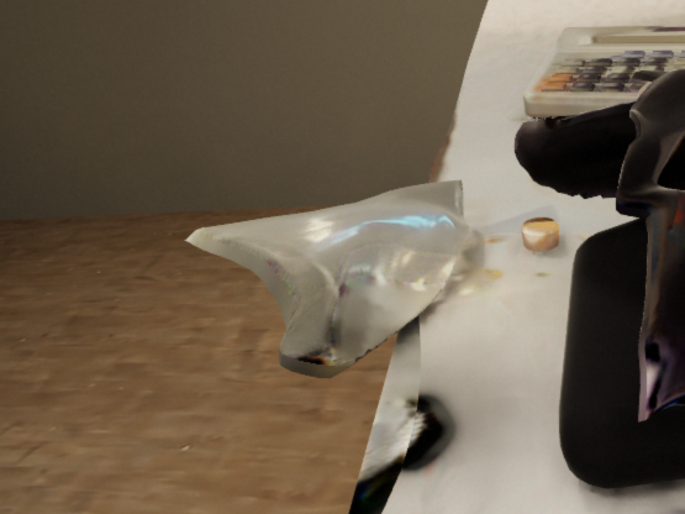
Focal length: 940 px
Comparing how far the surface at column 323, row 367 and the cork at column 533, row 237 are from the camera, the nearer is the surface at column 323, row 367.
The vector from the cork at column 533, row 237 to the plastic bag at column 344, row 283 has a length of nine centimetres.
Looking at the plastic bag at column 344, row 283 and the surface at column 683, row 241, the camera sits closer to the surface at column 683, row 241.
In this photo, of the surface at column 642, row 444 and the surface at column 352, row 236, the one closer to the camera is the surface at column 642, row 444.
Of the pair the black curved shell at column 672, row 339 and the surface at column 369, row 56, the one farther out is the surface at column 369, row 56.
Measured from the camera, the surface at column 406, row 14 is two hundred twenty-eight centimetres away.
